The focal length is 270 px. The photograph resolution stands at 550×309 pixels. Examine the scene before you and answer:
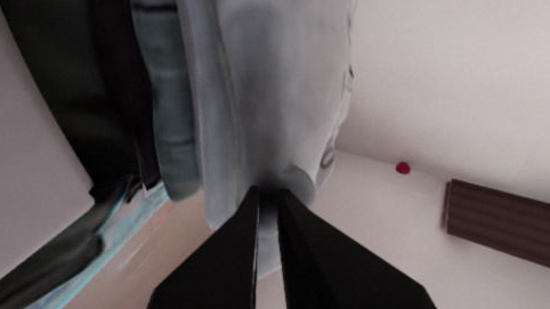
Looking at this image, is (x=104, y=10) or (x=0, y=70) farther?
(x=104, y=10)

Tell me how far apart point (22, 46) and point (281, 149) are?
0.491 feet

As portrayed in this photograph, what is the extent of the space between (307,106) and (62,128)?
0.508ft

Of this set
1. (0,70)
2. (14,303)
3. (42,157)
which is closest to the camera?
(0,70)

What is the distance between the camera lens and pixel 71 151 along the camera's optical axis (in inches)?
5.69

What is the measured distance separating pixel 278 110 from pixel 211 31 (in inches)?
1.85

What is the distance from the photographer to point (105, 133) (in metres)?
0.182

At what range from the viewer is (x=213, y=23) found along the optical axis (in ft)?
0.370

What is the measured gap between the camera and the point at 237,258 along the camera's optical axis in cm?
6.2

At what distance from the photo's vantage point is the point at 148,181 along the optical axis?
23.2 centimetres

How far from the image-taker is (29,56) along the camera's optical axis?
0.135m

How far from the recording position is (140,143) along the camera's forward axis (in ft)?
0.683

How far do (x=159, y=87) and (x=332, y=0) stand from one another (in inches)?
4.53

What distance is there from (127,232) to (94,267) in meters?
0.039

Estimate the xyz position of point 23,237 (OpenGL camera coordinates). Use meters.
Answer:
(-0.134, -0.044, -0.131)

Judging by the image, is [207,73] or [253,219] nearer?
[253,219]

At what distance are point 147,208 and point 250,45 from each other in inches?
9.32

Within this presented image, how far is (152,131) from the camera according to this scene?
0.205 metres

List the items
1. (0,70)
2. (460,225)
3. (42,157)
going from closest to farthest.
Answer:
(0,70)
(42,157)
(460,225)

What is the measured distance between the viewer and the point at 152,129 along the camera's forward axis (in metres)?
0.204

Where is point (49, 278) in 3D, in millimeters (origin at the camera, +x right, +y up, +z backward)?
(-148, -81, -164)

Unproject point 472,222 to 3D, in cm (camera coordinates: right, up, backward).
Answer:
(112.4, -39.1, -167.4)

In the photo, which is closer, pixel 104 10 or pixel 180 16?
pixel 180 16
